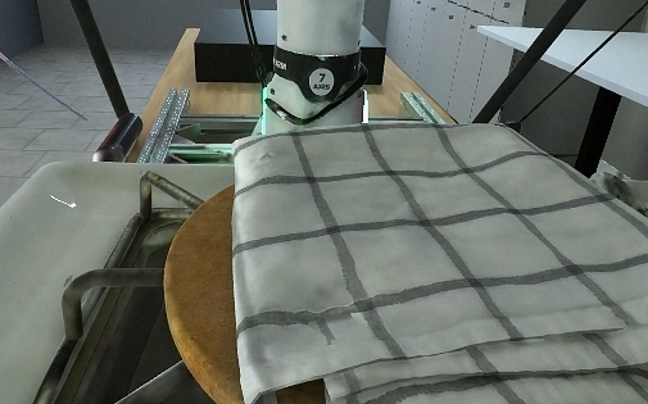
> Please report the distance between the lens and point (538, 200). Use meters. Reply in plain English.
The picture puts point (538, 200) at a depth of 0.221m.
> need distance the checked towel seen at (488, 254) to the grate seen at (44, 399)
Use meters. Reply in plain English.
The segment joining the checked towel seen at (488, 254) and the grate seen at (44, 399) has a length of 0.172m.
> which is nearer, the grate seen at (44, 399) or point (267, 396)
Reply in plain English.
Between the grate seen at (44, 399) and point (267, 396), the lens is nearest to point (267, 396).
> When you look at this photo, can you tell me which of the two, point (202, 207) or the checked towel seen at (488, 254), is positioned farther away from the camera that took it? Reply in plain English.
Comparing how far point (202, 207) and the checked towel seen at (488, 254) are from the camera, the farther is point (202, 207).
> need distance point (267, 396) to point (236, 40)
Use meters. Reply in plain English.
Taking depth into account, point (267, 396) and point (236, 40) are 1.124m apart.
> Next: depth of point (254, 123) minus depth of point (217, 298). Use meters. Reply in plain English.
With point (217, 298) set to zero depth, point (254, 123) sits at 0.682m.
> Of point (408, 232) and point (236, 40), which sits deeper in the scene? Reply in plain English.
Measured from the camera, the farther of point (408, 232) and point (236, 40) is point (236, 40).
